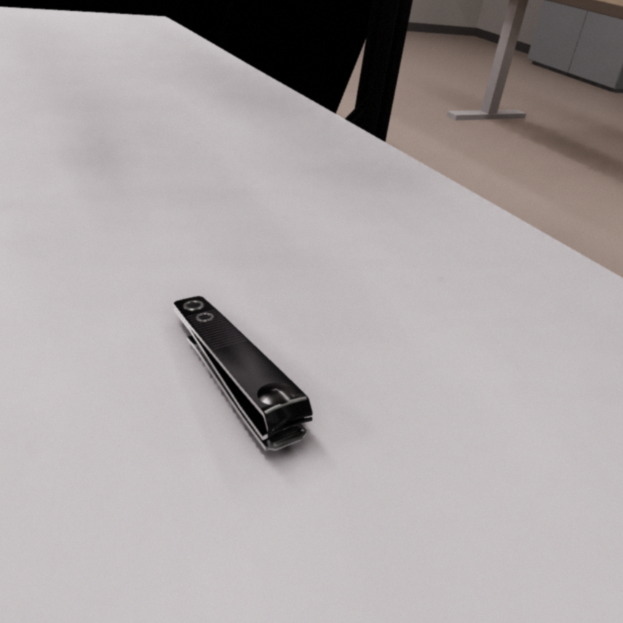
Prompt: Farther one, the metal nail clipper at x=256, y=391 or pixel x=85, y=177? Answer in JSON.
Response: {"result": "pixel x=85, y=177"}

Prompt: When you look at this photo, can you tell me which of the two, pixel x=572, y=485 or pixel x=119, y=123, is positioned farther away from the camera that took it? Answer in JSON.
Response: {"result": "pixel x=119, y=123"}

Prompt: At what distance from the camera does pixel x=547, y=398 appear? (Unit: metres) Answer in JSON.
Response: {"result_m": 0.160}

